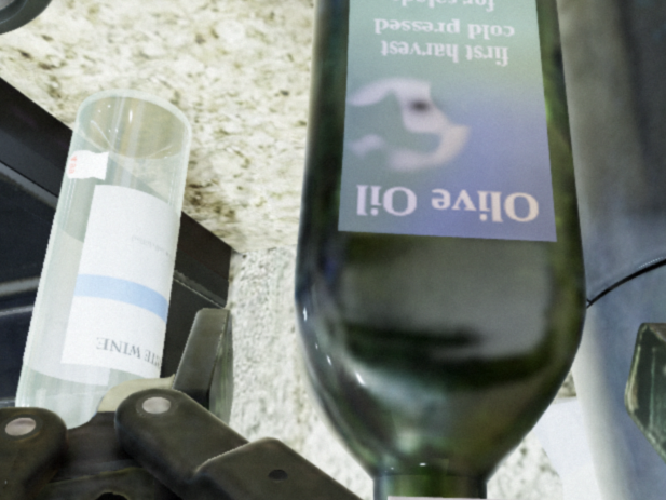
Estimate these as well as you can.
What's the depth to the dark green bottle located at column 456, row 77? Tell me briefly.
Looks like 20.2 cm.
Depth of the point at column 199, row 392 from the viewer? Tell me briefly.
Depth: 11.7 cm.
Tell me if the point at column 568, row 31 is beyond 69 cm from the camera. Answer yes or no.
no
hey which is further back, the point at column 136, row 388 or the clear bottle located at column 105, row 181
Tell me briefly.
It's the clear bottle located at column 105, row 181.
What distance separates the point at column 25, row 198 from the camera? Tell me briefly.
Estimated at 46.1 cm.
